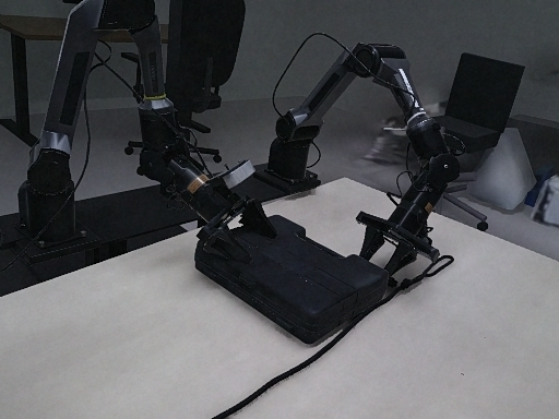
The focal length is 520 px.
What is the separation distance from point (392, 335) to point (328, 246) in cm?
28.6

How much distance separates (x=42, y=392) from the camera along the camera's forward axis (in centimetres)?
61.3

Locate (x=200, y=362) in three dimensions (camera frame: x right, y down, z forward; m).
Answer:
(-0.106, 0.206, 0.698)

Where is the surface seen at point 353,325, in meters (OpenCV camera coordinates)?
(0.116, 0.182, 0.814)

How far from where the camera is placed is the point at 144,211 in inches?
41.35

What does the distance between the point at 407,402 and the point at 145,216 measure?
0.603m

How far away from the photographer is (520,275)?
3.507ft

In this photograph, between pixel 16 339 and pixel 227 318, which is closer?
pixel 16 339

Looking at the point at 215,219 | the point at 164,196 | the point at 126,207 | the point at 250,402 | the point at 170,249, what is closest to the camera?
the point at 250,402

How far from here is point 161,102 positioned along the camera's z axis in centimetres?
83.1

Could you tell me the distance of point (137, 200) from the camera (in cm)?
109.1

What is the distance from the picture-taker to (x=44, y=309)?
75.1 centimetres

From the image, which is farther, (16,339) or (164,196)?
(164,196)

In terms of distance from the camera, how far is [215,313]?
0.801 metres

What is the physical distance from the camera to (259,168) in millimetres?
1371

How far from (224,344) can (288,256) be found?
0.656ft

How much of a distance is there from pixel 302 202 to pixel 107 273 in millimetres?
535
